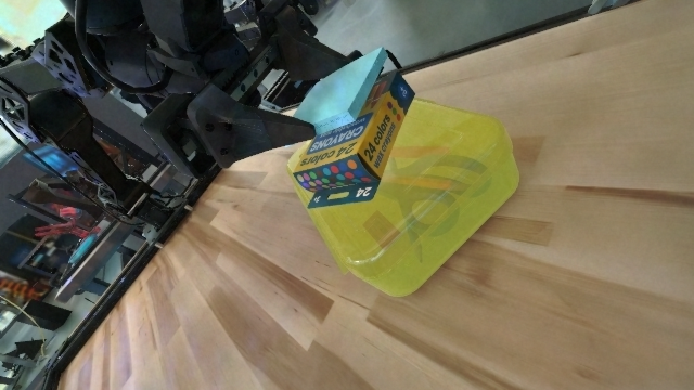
Question: I'm trying to figure out if the spot at pixel (609, 229) or the spot at pixel (240, 322) is closer to the camera. Which?
Answer: The spot at pixel (609, 229) is closer.

Question: Checking: how far is the spot at pixel (356, 102) from my camera right now? Use inches.
Answer: About 7.5 inches.

Question: How far back from the lens is the spot at pixel (294, 267)? Use inches.
Answer: It's roughly 12.5 inches from the lens.

Question: Could you estimate how far the spot at pixel (269, 382) is from the camera? Use inches.
Answer: Its depth is about 9.6 inches.

